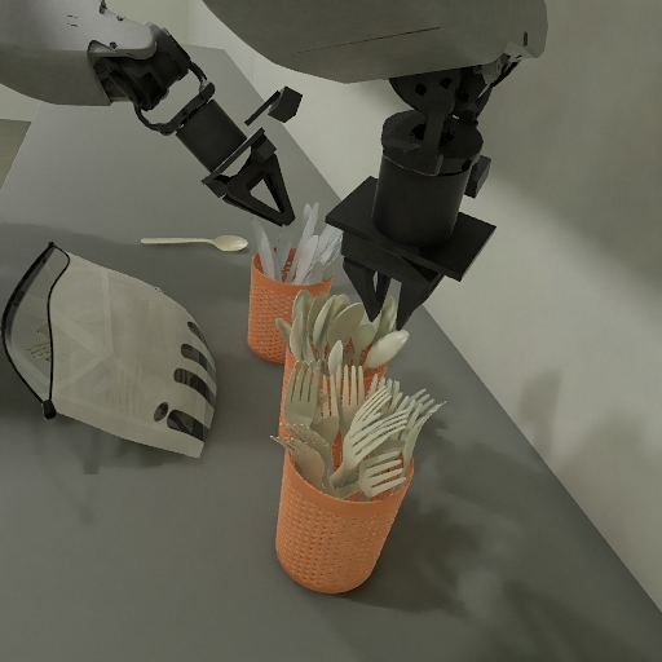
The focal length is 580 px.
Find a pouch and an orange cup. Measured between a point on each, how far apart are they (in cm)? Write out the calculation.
Pouch: at (122, 343), depth: about 54.0 cm
Orange cup: at (304, 551), depth: about 41.8 cm
Gap across the image: about 22.8 cm
Depth gap = 54.0 - 41.8 = 12.2 cm
Straight-line distance = sqrt(gap across the image^2 + depth gap^2) = sqrt(22.8^2 + 12.2^2) = 25.9 cm
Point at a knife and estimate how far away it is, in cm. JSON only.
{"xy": [301, 276], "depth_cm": 63.9}
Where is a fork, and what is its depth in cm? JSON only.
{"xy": [320, 423], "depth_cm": 43.5}
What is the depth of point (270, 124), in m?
1.579
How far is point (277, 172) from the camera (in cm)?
65.2
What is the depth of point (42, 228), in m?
0.853
